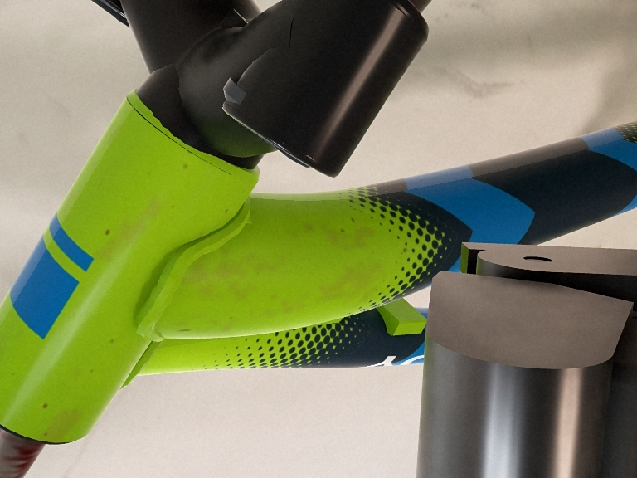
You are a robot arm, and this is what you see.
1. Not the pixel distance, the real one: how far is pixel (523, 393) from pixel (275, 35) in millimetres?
129
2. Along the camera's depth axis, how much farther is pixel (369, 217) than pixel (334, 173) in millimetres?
109
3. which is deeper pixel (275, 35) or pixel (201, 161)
pixel (201, 161)
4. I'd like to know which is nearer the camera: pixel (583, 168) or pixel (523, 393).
pixel (523, 393)
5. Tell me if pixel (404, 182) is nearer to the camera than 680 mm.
Yes.
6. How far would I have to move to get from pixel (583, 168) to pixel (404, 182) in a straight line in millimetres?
110
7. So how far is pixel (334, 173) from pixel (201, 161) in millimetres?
53
